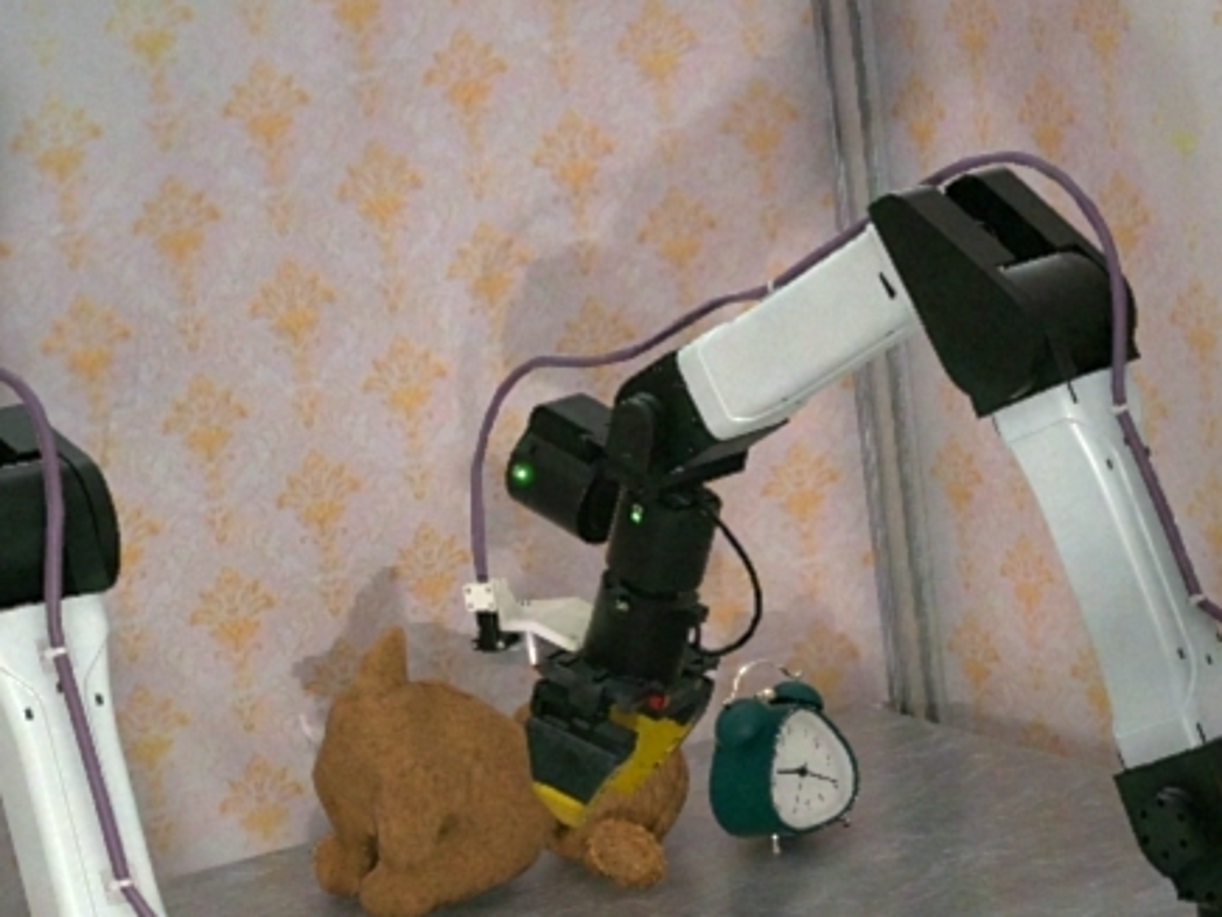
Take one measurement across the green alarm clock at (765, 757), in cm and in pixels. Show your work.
True size ≈ 8.6 cm
Endpoints: (709, 780), (838, 729)
Size in the image = √((838 − 709)² + (780 − 729)²) = 139 px
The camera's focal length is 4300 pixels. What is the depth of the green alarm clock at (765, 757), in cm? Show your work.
Distance from the camera = focal length × true size / size in the image = 4300 × 8.6 / 139 = 266.0 cm
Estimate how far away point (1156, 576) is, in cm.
216.6
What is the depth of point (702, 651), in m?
2.415
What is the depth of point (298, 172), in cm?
273.0
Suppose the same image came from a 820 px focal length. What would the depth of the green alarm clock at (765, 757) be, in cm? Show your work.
Distance from the camera = focal length × true size / size in the image = 820 × 8.6 / 139 = 50.7 cm
